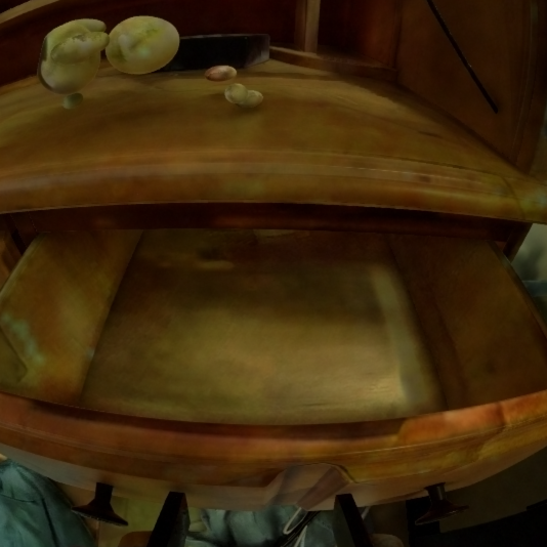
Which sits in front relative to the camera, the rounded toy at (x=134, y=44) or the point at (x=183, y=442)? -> point at (x=183, y=442)
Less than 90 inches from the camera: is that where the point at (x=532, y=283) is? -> yes
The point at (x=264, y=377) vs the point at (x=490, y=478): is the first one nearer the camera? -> yes
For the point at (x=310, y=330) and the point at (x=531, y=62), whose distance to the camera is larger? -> point at (x=310, y=330)
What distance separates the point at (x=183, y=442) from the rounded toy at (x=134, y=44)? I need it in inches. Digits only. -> 7.4
